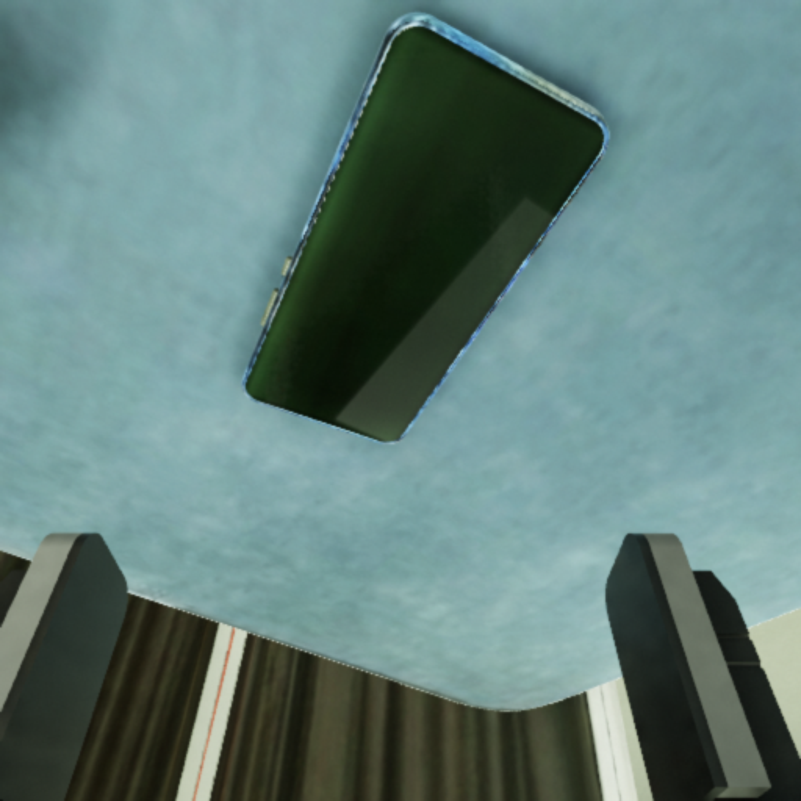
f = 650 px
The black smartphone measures 75mm across.
